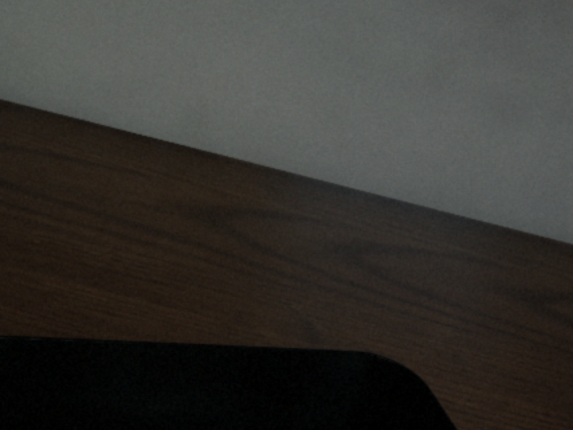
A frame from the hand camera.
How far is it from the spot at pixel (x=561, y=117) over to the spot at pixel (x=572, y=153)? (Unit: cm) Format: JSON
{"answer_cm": 2.7}
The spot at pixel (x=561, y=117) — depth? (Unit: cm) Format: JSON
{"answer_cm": 62.2}
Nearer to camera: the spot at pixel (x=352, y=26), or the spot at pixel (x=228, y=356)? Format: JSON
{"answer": "spot at pixel (x=228, y=356)"}
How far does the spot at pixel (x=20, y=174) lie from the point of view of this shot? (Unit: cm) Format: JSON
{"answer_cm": 54.5}
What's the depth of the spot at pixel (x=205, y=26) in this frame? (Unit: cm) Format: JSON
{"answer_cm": 61.2}
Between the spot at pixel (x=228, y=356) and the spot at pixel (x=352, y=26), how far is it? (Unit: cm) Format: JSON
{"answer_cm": 31.2}
